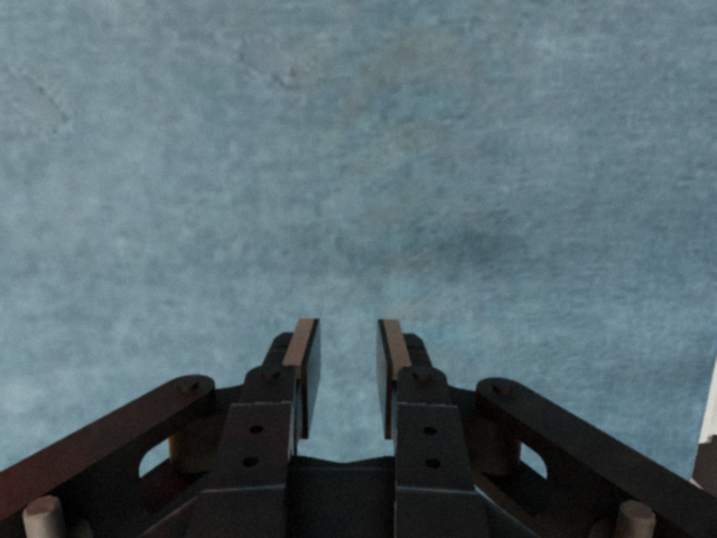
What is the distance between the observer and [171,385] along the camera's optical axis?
0.111m

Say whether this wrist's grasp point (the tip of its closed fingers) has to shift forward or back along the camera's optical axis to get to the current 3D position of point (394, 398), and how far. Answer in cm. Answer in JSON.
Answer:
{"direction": "back", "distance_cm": 3.6}

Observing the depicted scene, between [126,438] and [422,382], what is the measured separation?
6.4cm

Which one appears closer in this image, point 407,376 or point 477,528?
point 477,528

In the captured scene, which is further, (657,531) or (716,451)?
(716,451)

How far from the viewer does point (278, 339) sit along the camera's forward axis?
149 millimetres

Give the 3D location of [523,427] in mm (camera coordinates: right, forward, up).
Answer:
(34, 98, -33)

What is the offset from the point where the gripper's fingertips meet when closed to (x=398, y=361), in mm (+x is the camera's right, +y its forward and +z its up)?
(14, -29, 3)

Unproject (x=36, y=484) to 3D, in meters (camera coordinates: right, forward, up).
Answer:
(-0.053, 0.079, -0.036)

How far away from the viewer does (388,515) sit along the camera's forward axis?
7.5cm

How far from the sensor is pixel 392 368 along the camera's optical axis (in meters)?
0.124

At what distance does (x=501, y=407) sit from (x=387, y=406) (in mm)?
34

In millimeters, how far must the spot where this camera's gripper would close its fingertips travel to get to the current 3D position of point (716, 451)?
330

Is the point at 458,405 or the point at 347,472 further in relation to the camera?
the point at 458,405

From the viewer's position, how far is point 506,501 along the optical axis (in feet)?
0.344

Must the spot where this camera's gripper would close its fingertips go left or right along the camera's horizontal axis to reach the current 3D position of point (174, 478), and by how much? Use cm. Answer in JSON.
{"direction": "left", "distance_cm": 3.9}

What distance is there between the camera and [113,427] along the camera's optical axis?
0.310 ft

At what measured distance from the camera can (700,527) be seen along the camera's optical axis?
7.2cm

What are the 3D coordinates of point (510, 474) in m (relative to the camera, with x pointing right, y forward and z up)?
(0.036, 0.111, -0.048)

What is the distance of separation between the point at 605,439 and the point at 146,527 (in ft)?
0.307

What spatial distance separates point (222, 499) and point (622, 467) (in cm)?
6.9

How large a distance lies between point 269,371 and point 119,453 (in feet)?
0.119

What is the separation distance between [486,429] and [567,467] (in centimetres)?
2.2

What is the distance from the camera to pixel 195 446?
4.26 inches

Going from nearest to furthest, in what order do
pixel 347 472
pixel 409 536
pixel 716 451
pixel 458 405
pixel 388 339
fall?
pixel 409 536 < pixel 347 472 < pixel 458 405 < pixel 388 339 < pixel 716 451

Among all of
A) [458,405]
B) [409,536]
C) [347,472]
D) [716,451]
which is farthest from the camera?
[716,451]

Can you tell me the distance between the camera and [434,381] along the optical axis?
0.374 ft
